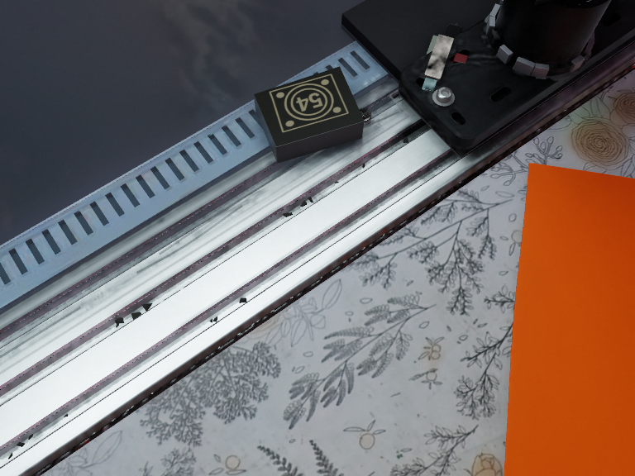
Please tell me whether the spot at (513, 177) or the spot at (398, 388) is farther from the camera. -> the spot at (513, 177)
Distance of the spot at (589, 186) from the lens? [cm] Round it. Write numbers in words. -> forty-one centimetres
Distance of the small black box near (289, 109) from the lens? [cm] Round it. Write numbers in words. -> forty centimetres
What's the range from the camera to the spot at (435, 316)? [cm] Round it. Write numbers in words. -> thirty-seven centimetres
